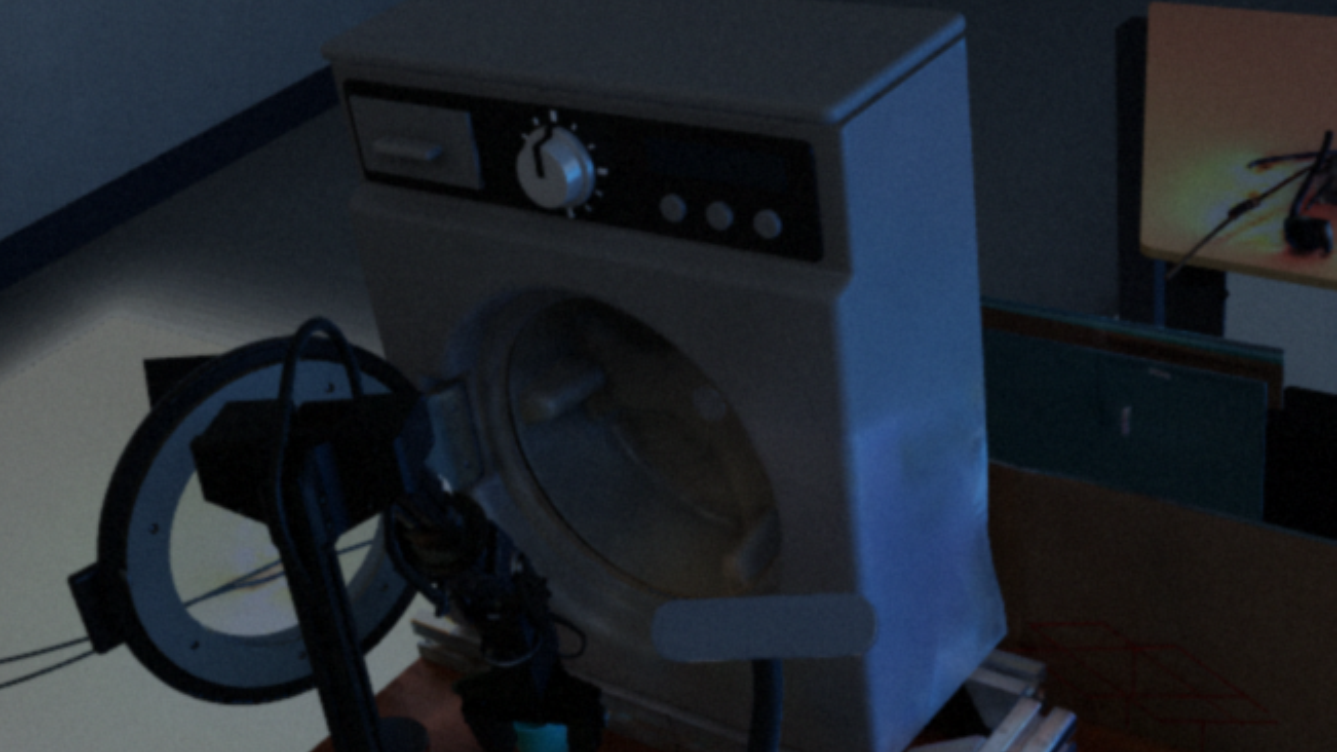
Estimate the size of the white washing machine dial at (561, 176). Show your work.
Actual span ≈ 4.8 cm
Edges: (525, 140), (585, 200)
Span in the image = √((585 − 525)² + (200 − 140)²) = 85 px
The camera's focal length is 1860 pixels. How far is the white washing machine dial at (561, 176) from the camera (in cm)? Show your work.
Depth = focal length × actual span / span in the image = 1860 × 4.8 / 85 = 105.0 cm
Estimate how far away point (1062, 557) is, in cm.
124.7
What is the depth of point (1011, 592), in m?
1.29
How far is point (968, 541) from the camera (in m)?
1.19
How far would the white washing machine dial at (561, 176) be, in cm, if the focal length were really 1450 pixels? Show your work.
Depth = focal length × actual span / span in the image = 1450 × 4.8 / 85 = 81.9 cm
